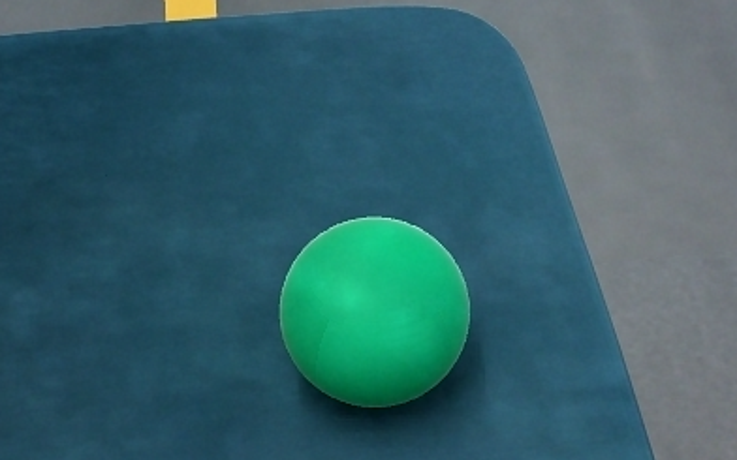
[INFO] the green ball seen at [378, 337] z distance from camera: 74.7 cm
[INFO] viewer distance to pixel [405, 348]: 75.0 cm
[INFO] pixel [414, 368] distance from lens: 75.5 cm
